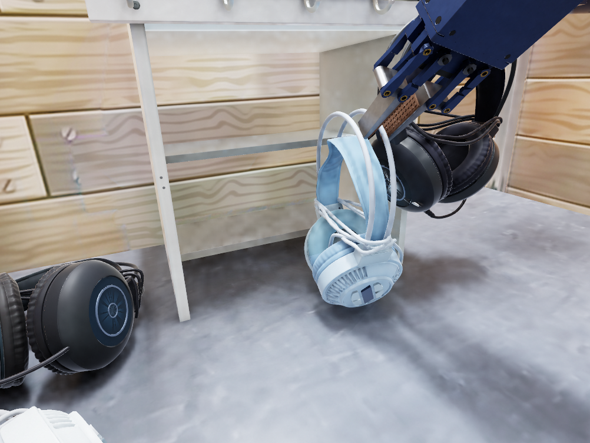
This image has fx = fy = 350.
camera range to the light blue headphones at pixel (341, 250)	38 cm
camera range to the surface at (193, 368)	36 cm
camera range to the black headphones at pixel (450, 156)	46 cm
